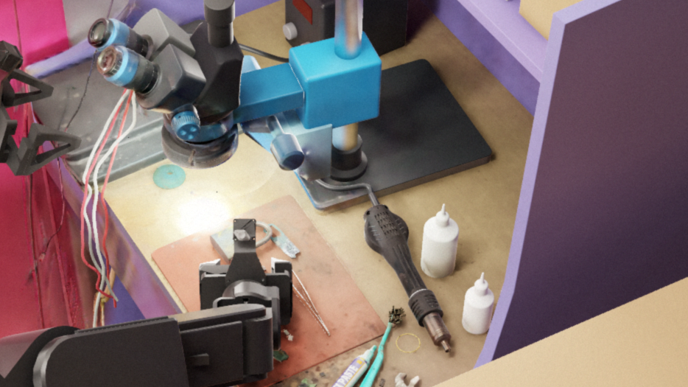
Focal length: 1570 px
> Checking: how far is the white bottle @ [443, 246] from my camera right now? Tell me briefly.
About 1.87m.
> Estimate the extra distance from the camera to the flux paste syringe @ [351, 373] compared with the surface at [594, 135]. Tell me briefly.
Something like 0.35m.
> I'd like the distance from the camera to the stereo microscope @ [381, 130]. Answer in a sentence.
It's roughly 2.06m from the lens.
